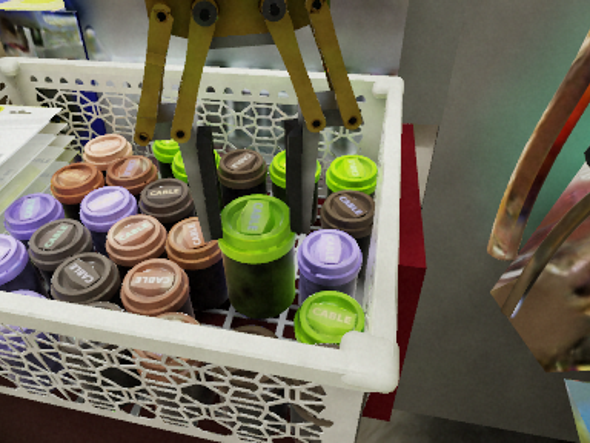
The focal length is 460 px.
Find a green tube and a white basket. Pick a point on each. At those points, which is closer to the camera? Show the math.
Green tube: pixel (254, 249), depth ≈ 27.2 cm
White basket: pixel (341, 371), depth ≈ 21.0 cm
Compare the depths: 21.0 < 27.2
Closer: white basket
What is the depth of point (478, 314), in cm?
94.4
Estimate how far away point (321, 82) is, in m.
0.44
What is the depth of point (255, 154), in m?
0.47
